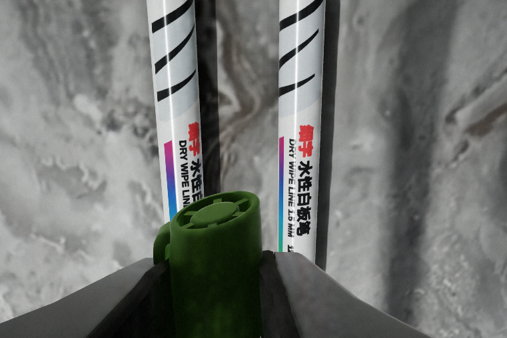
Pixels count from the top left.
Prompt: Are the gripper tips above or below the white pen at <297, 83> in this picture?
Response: Below.

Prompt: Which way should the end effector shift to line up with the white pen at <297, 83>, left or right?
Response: right

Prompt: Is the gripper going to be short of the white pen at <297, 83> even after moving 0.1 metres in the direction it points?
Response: No.

